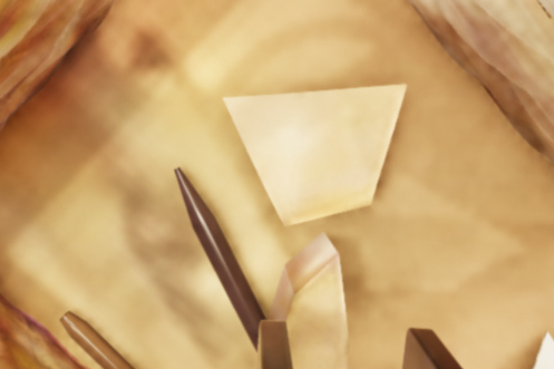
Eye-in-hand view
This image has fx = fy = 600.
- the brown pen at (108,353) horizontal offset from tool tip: left 0.08 m
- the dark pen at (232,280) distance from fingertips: 0.05 m
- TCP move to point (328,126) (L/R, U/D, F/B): left 0.00 m, up 0.06 m and forward 0.03 m
